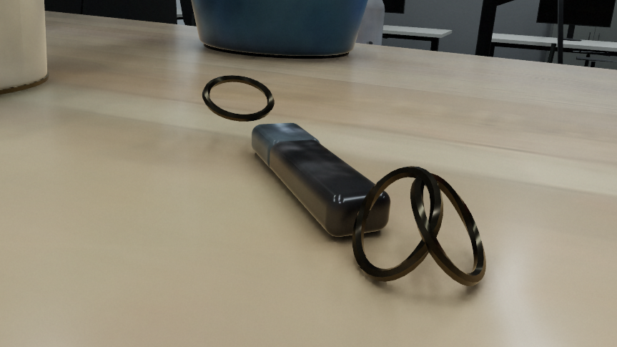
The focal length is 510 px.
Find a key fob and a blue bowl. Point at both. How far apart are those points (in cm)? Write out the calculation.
Key fob: pixel (342, 197), depth ≈ 8.3 cm
Blue bowl: pixel (236, 21), depth ≈ 28.0 cm
Offset in the image plane ≈ 9.9 cm
Depth offset = 28.0 − 8.3 = 19.7 cm
Distance = √(offset in the image plane² + depth offset²) = √(9.9² + 19.7²) = 22.0 cm
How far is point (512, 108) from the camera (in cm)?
20.2
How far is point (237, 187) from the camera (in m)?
0.103
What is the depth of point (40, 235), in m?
0.079
